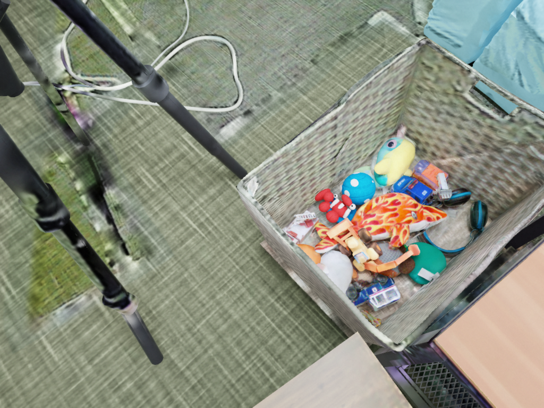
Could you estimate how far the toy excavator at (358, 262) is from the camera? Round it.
The camera is 38in from the toy excavator at (358, 262).

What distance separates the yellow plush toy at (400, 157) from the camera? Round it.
Close to 42in.

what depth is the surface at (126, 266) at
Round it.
The depth is 43in.

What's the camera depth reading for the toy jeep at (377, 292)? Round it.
Estimated at 38in.

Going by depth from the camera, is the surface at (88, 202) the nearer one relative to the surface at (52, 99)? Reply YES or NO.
NO

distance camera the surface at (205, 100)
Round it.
51in.

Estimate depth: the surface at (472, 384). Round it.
It's 20in away.

